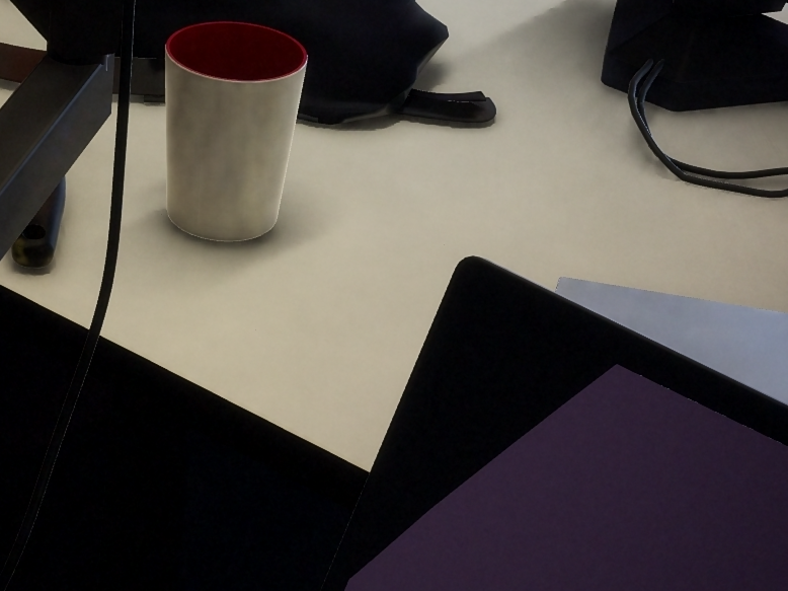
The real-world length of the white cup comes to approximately 0.13 metres.
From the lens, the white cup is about 2.09 metres away.
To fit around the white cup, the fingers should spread 0.08 metres.
